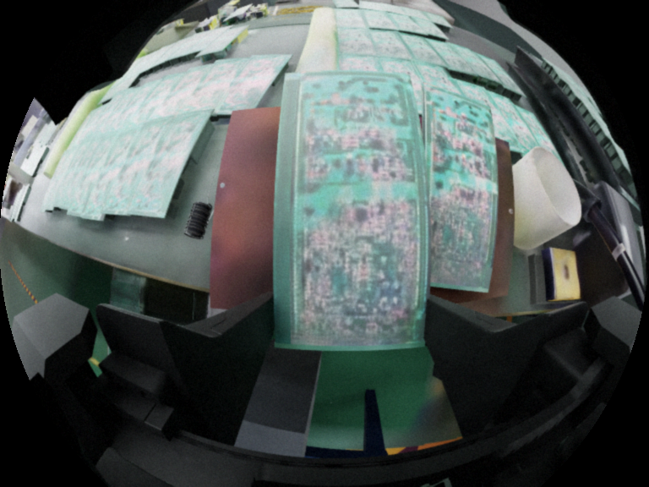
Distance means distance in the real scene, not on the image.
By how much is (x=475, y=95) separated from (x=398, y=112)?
0.259m

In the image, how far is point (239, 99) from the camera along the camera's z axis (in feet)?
0.706

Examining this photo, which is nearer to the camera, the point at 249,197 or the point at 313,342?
the point at 313,342

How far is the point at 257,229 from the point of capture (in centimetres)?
14.9

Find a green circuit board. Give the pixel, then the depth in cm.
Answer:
(374, 281), 9.3 cm

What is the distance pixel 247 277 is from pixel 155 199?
126 millimetres

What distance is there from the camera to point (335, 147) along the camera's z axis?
0.096 metres

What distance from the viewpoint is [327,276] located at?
94mm

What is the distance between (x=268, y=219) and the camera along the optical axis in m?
0.149

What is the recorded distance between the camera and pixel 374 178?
0.094 metres

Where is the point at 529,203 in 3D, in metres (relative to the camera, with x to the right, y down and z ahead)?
(0.171, -0.033, 0.130)

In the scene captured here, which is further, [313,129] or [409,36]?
[409,36]

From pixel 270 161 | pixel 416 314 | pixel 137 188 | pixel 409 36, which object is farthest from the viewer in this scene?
pixel 409 36

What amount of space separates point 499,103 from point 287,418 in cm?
47.8

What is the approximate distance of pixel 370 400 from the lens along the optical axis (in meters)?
0.648

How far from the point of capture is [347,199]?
0.311 feet

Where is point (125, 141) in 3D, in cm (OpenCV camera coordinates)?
(-27.7, -14.2, 20.1)

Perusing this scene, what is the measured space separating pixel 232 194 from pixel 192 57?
433 millimetres
